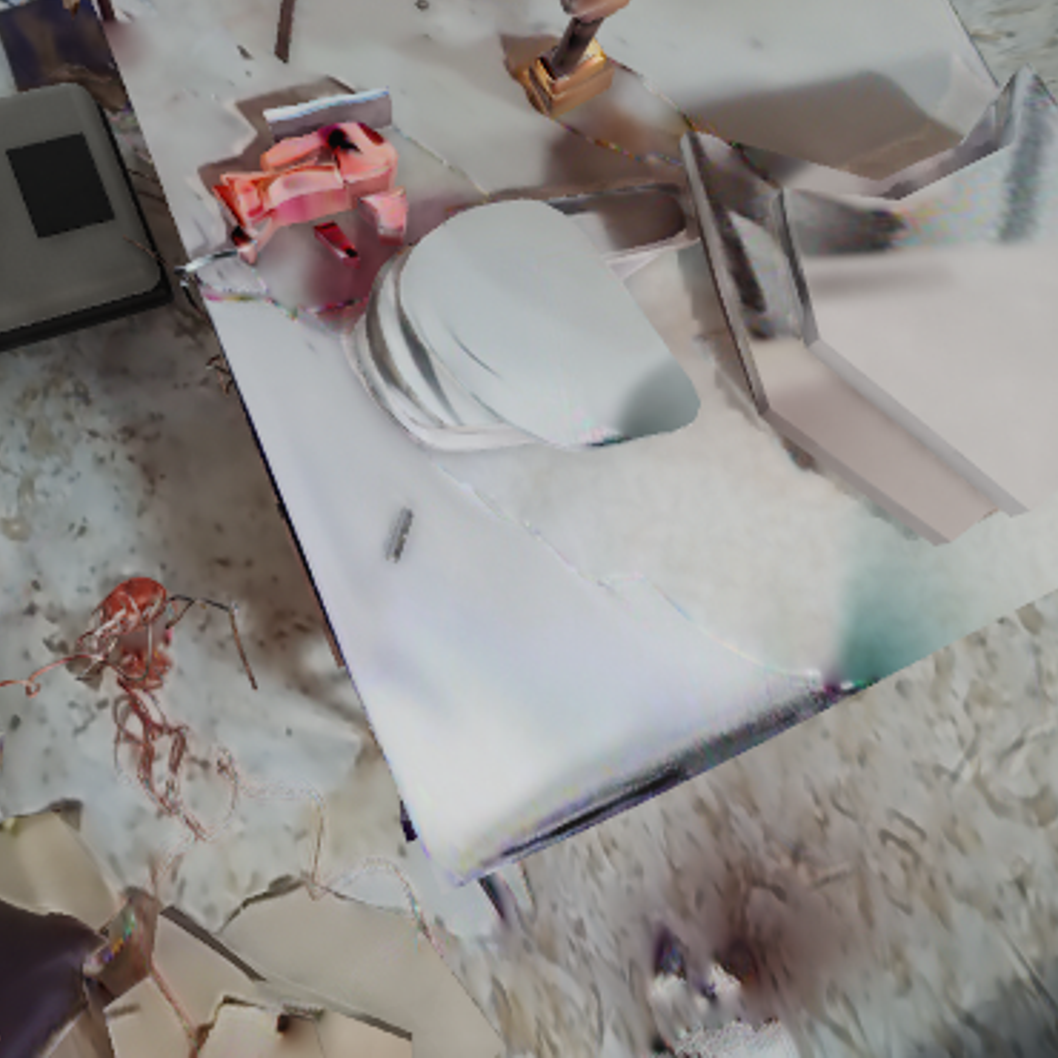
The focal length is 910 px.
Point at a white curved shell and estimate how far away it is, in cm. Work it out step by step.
Pixel: (487, 327)
Edges: (448, 220), (626, 442)
Span in the image = √((626 − 448)² + (442 − 220)²) = 285 px
True span ≈ 34.1 cm
Depth = focal length × true span / span in the image = 910 × 34.1 / 285 = 108.9 cm
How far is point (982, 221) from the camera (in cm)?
120.8
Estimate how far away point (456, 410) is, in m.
1.072
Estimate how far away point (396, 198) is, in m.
1.101
